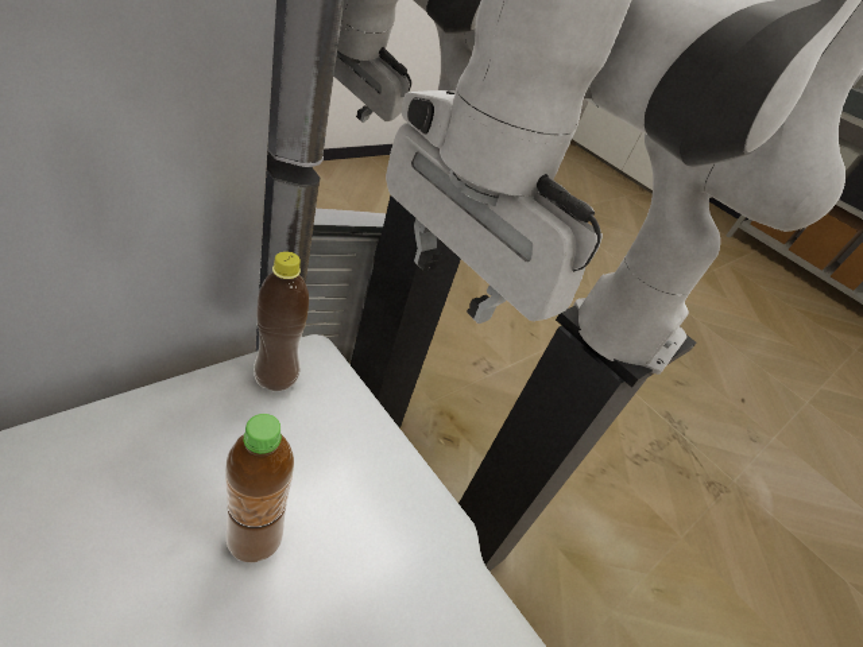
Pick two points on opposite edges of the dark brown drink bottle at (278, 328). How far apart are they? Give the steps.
Actual size ≈ 5.6 cm
Opposite edges: (258, 327), (303, 331)
Size in the image = √((303 - 258)² + (331 - 327)²) = 45 px
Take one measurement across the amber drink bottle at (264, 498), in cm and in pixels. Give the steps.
Actual size ≈ 5.7 cm
Opposite edges: (226, 498), (288, 498)
Size in the image = 288 - 226 = 62 px
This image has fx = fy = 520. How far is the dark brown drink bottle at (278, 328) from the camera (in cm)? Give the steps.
Depth = focal length · actual size / size in the image = 520 · 5.6 / 45 = 64.7 cm
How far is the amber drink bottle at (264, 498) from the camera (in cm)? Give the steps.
Depth = focal length · actual size / size in the image = 520 · 5.7 / 62 = 47.8 cm
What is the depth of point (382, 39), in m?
0.708
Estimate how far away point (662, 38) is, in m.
0.322
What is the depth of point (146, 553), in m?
0.562
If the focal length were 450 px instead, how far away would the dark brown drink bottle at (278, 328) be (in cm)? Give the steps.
Depth = focal length · actual size / size in the image = 450 · 5.6 / 45 = 56.0 cm
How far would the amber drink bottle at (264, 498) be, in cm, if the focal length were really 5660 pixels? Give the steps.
Depth = focal length · actual size / size in the image = 5660 · 5.7 / 62 = 520.4 cm
